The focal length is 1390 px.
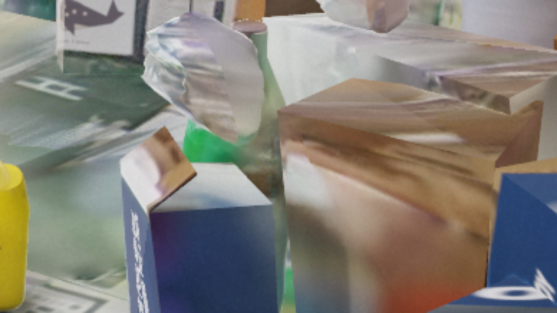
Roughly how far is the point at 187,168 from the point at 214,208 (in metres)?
0.043

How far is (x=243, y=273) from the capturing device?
125.1 cm

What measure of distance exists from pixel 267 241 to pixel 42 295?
345 mm

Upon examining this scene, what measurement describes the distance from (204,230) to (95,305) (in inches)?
11.62

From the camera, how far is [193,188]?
49.28 inches

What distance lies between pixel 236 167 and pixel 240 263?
0.379ft

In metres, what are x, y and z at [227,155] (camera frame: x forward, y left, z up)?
(1.366, 0.050, 0.001)

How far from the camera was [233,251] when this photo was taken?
124.1cm

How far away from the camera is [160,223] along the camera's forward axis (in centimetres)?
120.1

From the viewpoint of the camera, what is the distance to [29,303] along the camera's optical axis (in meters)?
1.468

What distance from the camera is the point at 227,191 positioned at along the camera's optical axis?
1.256 meters

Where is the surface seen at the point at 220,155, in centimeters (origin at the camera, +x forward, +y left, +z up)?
(137.1, 5.8, 0.1)

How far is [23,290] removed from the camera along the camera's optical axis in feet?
4.752

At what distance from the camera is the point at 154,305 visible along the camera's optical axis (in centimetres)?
124.7

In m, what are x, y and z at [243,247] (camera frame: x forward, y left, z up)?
(1.244, 0.032, -0.082)

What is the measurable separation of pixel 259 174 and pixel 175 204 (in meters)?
0.160

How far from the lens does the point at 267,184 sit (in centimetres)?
136.0

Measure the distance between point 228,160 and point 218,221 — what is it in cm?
15.0
